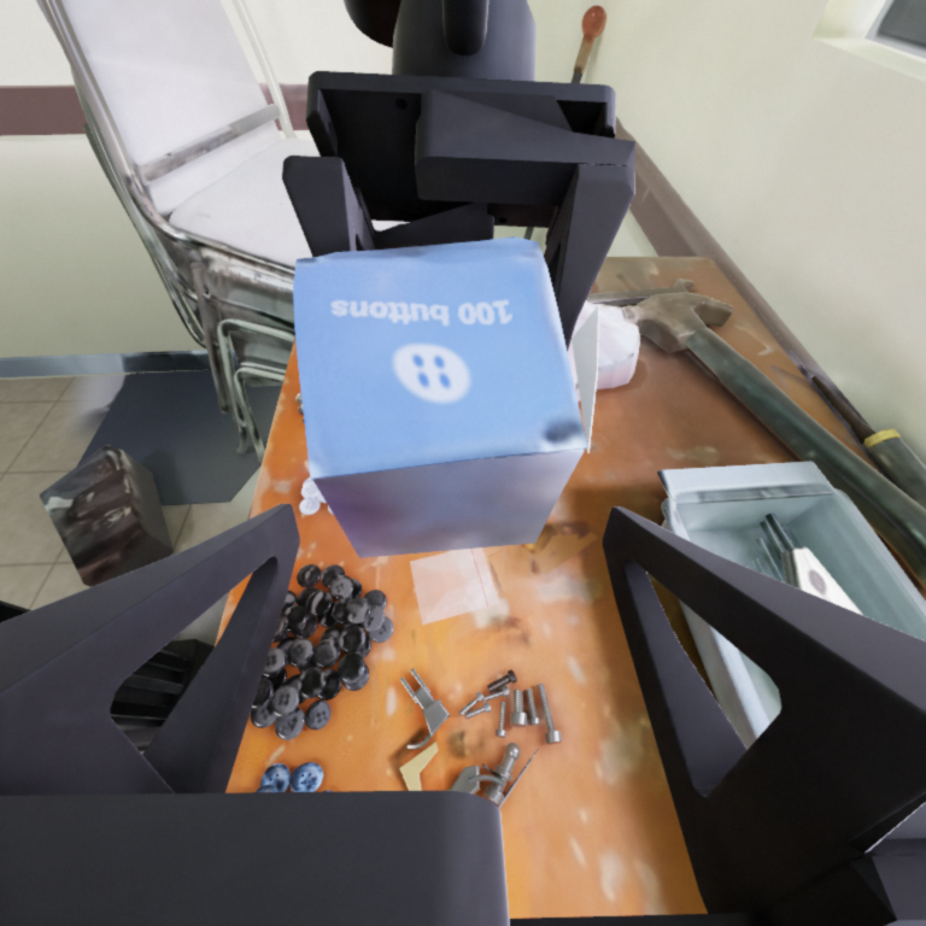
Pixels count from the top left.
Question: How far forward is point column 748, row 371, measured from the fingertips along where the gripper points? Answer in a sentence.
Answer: The along-axis distance from the fingertips to point column 748, row 371 works out to 242 mm.

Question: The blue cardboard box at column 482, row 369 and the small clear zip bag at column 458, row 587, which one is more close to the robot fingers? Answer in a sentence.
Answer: When the blue cardboard box at column 482, row 369 and the small clear zip bag at column 458, row 587 are compared by distance to the fingertips, the closer is the blue cardboard box.

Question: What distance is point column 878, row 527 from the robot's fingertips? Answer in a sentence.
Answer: Measured at the fingertips, my distance to point column 878, row 527 is 334 mm.

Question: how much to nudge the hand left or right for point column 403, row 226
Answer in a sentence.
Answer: Measured sideways from the fingers, the position of point column 403, row 226 is 21 mm left.

